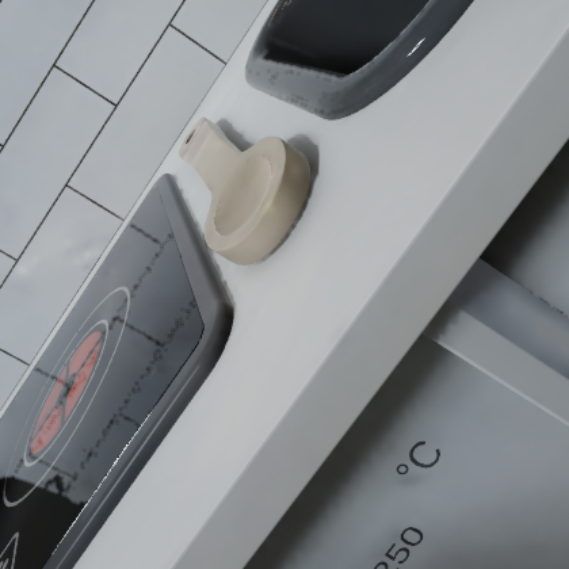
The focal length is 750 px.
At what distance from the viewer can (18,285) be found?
0.39 m

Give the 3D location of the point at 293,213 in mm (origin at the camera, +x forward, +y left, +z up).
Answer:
(183, -1, 18)

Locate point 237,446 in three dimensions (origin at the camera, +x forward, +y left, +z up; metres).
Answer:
(0.149, 0.010, -0.031)

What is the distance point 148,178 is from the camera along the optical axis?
0.39m

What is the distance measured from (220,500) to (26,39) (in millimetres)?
287

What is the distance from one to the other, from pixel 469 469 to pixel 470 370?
23mm

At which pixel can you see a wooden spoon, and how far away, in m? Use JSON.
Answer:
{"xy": [264, 180], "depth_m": 0.202}

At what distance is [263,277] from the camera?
0.18 metres

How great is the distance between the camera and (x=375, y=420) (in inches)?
6.19

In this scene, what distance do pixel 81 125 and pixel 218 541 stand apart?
10.86 inches

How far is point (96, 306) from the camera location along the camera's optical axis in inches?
12.39

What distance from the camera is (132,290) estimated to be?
0.28 meters

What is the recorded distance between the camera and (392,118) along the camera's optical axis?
0.554 ft

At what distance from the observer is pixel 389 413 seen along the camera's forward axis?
15.7 centimetres
